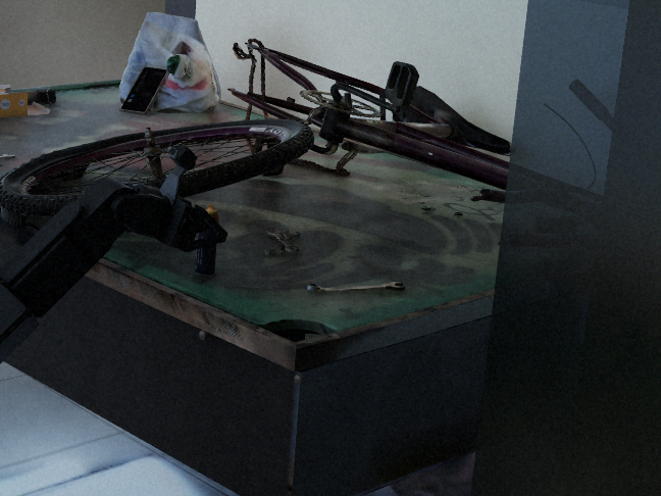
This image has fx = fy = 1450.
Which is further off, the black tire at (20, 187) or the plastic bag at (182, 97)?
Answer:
plastic bag
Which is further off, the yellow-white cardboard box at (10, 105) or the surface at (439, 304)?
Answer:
yellow-white cardboard box at (10, 105)
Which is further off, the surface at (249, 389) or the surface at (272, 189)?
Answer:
surface at (272, 189)
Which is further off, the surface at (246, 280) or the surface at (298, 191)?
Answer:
surface at (298, 191)
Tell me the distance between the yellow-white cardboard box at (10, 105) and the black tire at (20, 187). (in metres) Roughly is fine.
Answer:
0.9
